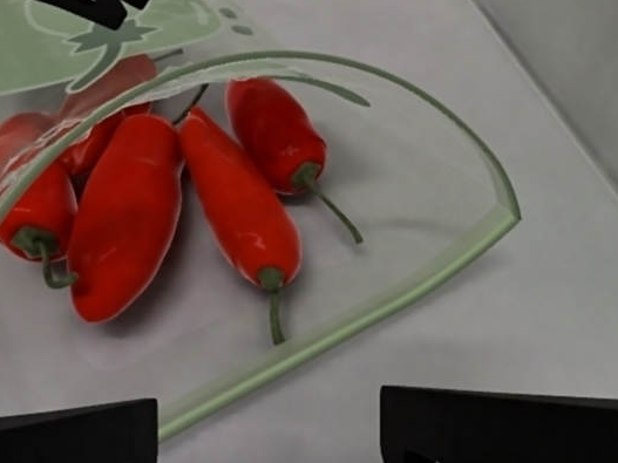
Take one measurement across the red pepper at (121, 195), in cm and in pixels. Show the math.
Real span ≈ 4.4 cm
Endpoints: (85, 187), (180, 210)
Apparent span = √((180 - 85)² + (210 - 187)²) = 98 px
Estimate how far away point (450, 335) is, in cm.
18.4
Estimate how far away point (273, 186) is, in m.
0.219
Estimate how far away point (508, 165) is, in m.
0.259
